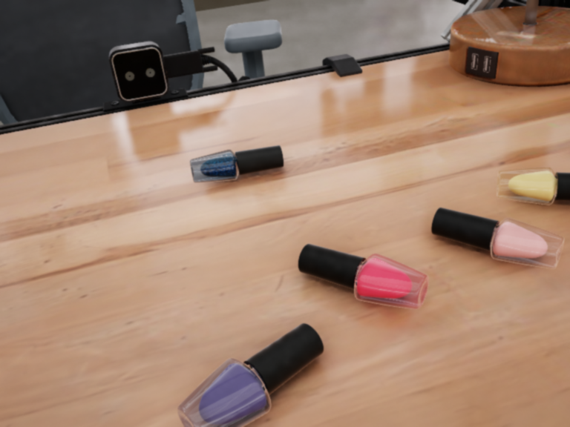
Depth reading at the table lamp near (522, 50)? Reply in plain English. Depth: 451 millimeters.
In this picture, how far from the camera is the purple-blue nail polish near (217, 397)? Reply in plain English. 202 millimeters from the camera.
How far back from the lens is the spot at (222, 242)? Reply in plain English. Roughly 314 millimeters from the viewpoint.
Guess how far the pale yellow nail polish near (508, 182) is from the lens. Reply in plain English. That's 313 millimeters.
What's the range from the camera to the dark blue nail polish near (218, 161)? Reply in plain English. About 362 millimeters.
